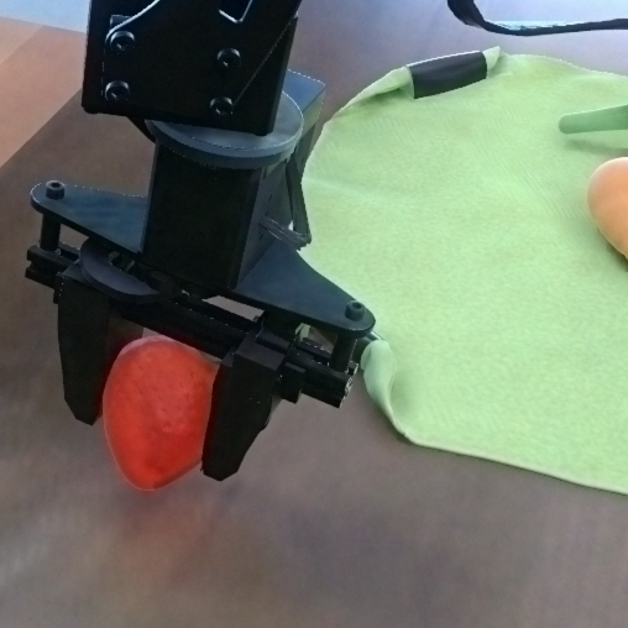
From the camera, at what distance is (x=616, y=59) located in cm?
63.0

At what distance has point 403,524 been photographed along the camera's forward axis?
36.3 cm

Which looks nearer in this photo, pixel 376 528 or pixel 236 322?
pixel 236 322

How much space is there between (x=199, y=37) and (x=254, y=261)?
7.6cm

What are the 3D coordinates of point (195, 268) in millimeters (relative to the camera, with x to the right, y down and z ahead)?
(-31, -12, 309)

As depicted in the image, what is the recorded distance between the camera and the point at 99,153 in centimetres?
52.6

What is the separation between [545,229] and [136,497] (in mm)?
220

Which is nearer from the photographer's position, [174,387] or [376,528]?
[174,387]

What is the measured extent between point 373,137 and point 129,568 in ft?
0.882

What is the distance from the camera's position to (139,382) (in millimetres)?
331

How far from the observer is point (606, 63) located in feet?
2.053

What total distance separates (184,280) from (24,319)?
13.9cm

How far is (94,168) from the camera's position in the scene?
20.30 inches

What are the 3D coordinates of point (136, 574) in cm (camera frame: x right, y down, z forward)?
(-5.2, 7.6, 34.1)

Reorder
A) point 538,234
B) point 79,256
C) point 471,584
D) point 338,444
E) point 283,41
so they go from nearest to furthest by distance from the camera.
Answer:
point 283,41 → point 79,256 → point 471,584 → point 338,444 → point 538,234

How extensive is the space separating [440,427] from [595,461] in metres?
0.051

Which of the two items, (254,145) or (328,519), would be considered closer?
(254,145)

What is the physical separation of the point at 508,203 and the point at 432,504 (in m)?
0.180

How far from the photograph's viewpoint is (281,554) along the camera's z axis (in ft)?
1.150

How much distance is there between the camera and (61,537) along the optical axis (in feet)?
1.151

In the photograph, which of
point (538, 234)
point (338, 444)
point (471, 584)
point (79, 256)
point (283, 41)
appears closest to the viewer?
point (283, 41)

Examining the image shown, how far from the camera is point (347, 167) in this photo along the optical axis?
52.5 centimetres

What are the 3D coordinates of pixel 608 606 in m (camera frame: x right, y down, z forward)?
(0.086, 0.085, 0.342)
